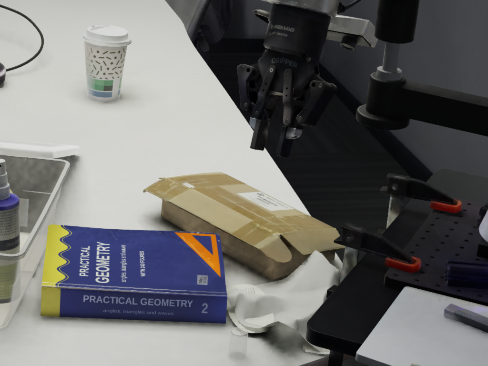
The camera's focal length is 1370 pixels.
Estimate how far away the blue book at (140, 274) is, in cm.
180.1
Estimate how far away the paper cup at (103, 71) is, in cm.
255.5
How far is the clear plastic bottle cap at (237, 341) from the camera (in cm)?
171.2
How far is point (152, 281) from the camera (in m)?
1.780
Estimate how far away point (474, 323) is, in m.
1.505
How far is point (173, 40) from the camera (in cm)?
294.6
